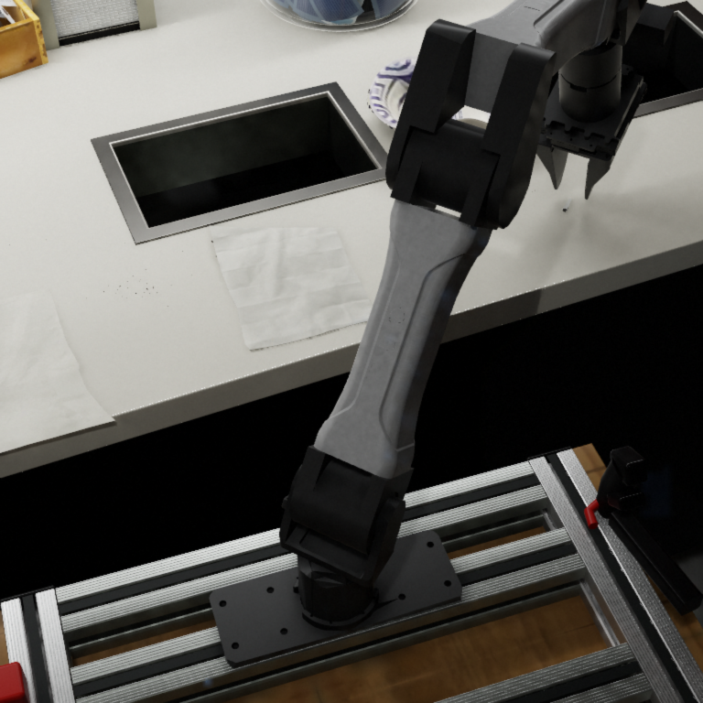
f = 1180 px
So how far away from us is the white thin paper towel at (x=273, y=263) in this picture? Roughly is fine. 115 cm
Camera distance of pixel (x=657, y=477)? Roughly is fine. 161 cm
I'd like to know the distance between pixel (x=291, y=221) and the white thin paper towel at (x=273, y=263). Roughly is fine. 7 cm
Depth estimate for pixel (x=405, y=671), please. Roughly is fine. 98 cm
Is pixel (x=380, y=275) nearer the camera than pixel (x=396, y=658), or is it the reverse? Pixel (x=396, y=658)
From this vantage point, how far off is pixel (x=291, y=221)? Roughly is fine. 120 cm
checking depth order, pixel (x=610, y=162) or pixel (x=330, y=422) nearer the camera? Pixel (x=330, y=422)
